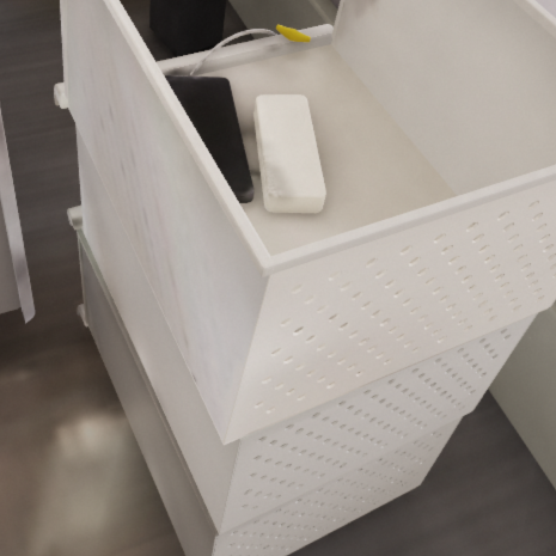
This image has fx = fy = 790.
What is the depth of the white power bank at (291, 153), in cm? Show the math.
Physical span ≈ 5.8 cm
Endpoints: (258, 157), (317, 150)
Apparent span = sqrt((317 - 258)^2 + (157 - 150)^2) = 59 px
Depth = focal length * physical span / apparent span = 790 * 5.8 / 59 = 77.7 cm
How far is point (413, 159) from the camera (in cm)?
80.9
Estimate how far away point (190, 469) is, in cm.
78.6
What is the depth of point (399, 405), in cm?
72.8
